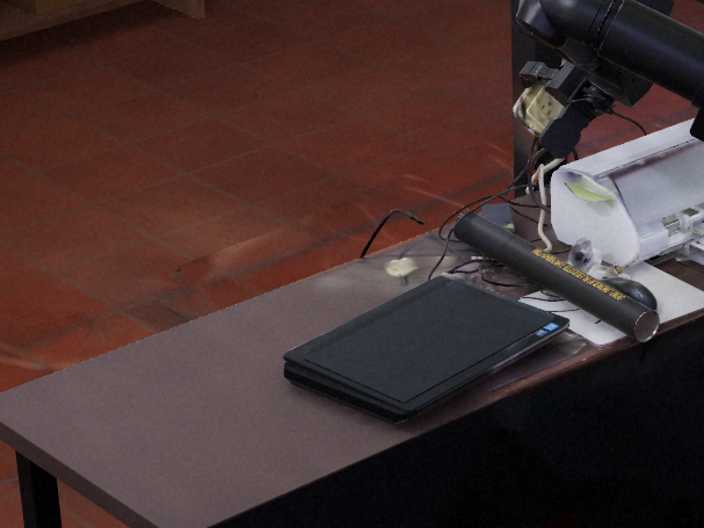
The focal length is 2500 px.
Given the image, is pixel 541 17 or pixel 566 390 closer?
pixel 541 17

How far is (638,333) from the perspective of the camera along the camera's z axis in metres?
3.538

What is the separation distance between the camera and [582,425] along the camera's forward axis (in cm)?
351.8

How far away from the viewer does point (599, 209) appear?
12.349 ft

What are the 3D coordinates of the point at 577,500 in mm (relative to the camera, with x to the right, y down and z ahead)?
(321, 337, 3553)

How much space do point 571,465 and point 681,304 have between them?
1.015 ft

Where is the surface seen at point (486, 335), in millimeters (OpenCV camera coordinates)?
(189, 101, 3514)

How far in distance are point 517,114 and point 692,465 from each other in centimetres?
59.3

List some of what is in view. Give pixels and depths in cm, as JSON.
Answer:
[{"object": "black tube", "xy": [588, 296], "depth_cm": 359.7}, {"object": "black laptop", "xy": [401, 351], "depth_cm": 347.6}]

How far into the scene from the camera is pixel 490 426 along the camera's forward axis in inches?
134.14

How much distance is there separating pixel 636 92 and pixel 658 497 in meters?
0.606

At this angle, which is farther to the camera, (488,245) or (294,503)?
(488,245)

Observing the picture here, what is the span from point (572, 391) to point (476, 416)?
17.4 cm

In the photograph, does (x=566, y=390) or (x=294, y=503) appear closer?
(x=294, y=503)

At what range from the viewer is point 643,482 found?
3.628m

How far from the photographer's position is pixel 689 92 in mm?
3196

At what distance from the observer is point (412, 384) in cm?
339.0

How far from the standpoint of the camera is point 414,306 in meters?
3.596
